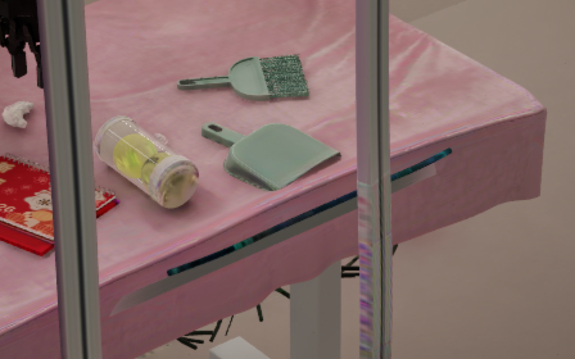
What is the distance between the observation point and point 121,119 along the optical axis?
13.997 ft

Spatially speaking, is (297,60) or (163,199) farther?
(297,60)

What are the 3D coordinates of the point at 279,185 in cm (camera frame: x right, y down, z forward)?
(-1.2, 0.8, 422.8)

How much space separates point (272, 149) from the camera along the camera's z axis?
4293mm

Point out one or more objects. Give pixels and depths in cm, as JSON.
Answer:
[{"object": "pale green brush", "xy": [247, 78], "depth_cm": 450.3}, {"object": "pale green dustpan", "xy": [261, 164], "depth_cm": 426.2}, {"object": "crumpled white scrap", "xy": [16, 116], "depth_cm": 439.3}, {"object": "clear tube", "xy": [149, 172], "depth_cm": 417.4}]

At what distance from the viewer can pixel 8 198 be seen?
13.785ft

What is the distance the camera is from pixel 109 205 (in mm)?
4197

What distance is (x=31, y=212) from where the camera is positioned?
4.168 metres

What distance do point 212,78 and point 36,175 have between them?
1.243ft

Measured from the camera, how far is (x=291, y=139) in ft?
14.168

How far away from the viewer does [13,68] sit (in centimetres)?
438.8

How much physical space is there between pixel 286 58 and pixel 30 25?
44.7cm

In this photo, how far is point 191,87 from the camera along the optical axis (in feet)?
14.717

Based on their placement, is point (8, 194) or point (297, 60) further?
point (297, 60)

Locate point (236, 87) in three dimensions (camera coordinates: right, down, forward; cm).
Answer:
(-7.7, -14.0, 448.0)

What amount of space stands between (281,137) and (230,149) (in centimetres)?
8.3

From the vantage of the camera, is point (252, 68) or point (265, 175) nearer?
point (265, 175)

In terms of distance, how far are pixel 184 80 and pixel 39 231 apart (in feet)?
1.562
